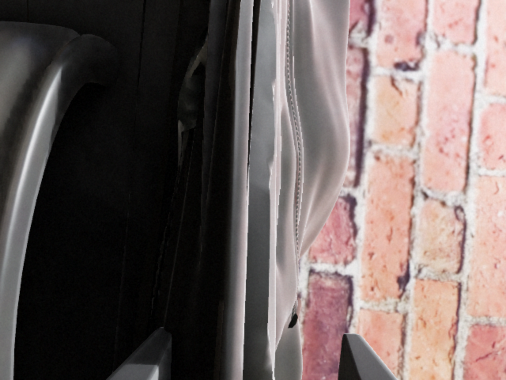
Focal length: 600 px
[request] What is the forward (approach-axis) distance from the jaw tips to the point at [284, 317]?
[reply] The along-axis distance from the fingertips to the point at [284, 317] works out to 14.6 cm.
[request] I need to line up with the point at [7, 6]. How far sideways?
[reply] Relative to the jaws, the side-to-side position of the point at [7, 6] is 4.2 cm left.
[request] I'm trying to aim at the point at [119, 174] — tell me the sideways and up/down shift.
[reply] Lining up the fingers on the point at [119, 174] means moving them 2.7 cm left and 2.6 cm up.
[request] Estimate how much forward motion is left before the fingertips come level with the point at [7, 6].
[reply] The forward distance from the fingertips along the approach axis to the point at [7, 6] is 2.0 cm.
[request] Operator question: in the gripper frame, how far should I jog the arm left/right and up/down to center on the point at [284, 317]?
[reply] In the tool frame, pointing the fingers straight at the point at [284, 317] calls for a shift of 0.8 cm right and 11.7 cm down.
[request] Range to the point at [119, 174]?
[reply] Looking through the camera, the point at [119, 174] is about 11.4 cm away.
